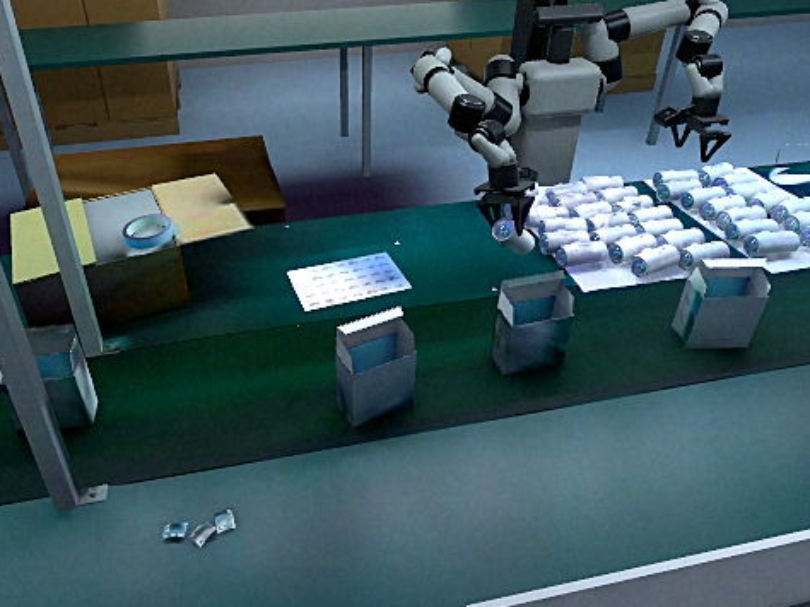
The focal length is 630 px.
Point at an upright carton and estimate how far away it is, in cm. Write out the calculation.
Pixel: (532, 339)
Opposite edges: (525, 374), (540, 273)
Span in pixels = sqrt((540 - 525)^2 + (374 - 273)^2) = 102 px
True span: about 18.1 cm
Depth = focal length * true span / span in pixels = 630 * 18.1 / 102 = 111.8 cm
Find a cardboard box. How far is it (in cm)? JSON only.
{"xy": [192, 199], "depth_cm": 134.0}
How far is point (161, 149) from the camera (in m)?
1.893
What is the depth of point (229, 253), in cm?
143.6
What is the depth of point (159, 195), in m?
1.359
